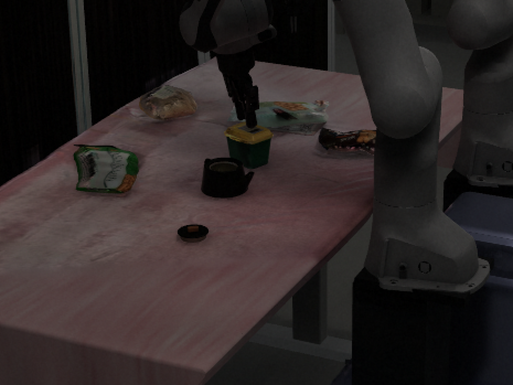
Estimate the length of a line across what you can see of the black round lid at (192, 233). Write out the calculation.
True size ~ 5.8 cm
Edges: (177, 233), (208, 233)
Size in pixels = 208 - 177 = 31 px
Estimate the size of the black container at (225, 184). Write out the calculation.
True size ~ 10.3 cm
Edges: (201, 178), (252, 178)
Size in pixels = 252 - 201 = 51 px
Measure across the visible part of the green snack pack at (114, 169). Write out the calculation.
True size ~ 13.2 cm
Edges: (77, 168), (138, 170)
Size in pixels = sqrt((138 - 77)**2 + (170 - 168)**2) = 61 px
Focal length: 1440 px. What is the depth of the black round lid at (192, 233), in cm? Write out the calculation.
Depth = focal length * true size / size in pixels = 1440 * 5.8 / 31 = 269.4 cm
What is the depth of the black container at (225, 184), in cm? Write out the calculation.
Depth = focal length * true size / size in pixels = 1440 * 10.3 / 51 = 290.8 cm
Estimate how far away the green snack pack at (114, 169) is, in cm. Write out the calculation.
Depth = focal length * true size / size in pixels = 1440 * 13.2 / 61 = 311.6 cm
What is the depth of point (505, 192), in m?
2.913
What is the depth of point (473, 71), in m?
2.887
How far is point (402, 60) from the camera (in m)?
2.355
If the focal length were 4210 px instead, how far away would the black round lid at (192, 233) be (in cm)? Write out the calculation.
Depth = focal length * true size / size in pixels = 4210 * 5.8 / 31 = 787.7 cm
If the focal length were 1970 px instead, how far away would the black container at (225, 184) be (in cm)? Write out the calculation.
Depth = focal length * true size / size in pixels = 1970 * 10.3 / 51 = 397.9 cm
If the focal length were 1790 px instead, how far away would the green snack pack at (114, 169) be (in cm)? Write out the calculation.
Depth = focal length * true size / size in pixels = 1790 * 13.2 / 61 = 387.3 cm
